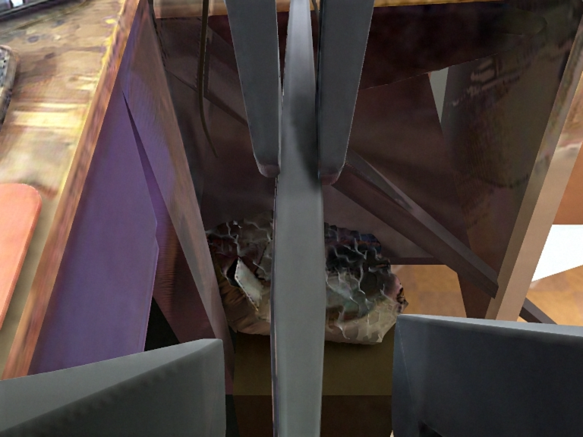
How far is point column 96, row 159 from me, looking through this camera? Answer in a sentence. Seen from the camera, point column 96, row 159 lies at a depth of 22.6 centimeters.
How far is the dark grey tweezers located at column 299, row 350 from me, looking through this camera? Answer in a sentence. Seen from the camera, the dark grey tweezers located at column 299, row 350 lies at a depth of 7.5 centimeters.
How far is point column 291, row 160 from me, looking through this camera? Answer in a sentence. Seen from the camera, point column 291, row 160 lies at a depth of 10.0 centimeters.
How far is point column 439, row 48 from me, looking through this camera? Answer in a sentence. Seen from the camera, point column 439, row 48 lies at a depth of 54.5 centimeters.
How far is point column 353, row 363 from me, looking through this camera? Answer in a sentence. Seen from the camera, point column 353, row 363 lies at a depth of 66.3 centimeters.
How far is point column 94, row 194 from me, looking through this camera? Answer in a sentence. Seen from the camera, point column 94, row 194 lies at a depth of 22.4 centimeters.
